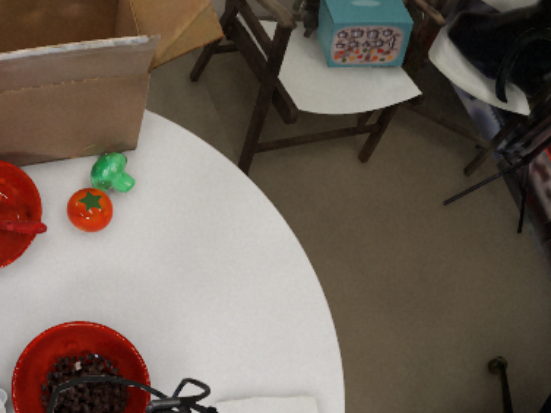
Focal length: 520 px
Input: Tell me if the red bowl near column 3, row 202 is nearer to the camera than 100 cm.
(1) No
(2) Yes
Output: (2) Yes
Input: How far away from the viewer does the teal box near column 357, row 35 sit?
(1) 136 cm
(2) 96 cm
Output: (1) 136 cm
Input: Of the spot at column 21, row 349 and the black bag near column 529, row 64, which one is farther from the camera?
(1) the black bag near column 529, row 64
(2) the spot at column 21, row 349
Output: (1) the black bag near column 529, row 64
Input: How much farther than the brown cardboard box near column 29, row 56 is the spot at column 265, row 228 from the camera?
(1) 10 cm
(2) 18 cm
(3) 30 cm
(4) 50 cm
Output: (3) 30 cm
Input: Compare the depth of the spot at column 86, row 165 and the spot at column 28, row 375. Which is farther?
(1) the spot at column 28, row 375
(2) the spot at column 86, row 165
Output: (2) the spot at column 86, row 165
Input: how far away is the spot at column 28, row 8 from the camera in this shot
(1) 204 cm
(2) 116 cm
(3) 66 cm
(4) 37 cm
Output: (3) 66 cm
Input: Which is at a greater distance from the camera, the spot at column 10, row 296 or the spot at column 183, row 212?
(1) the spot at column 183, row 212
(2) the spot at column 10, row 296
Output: (1) the spot at column 183, row 212
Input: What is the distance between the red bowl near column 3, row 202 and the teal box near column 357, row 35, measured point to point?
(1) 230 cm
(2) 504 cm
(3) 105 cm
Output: (3) 105 cm
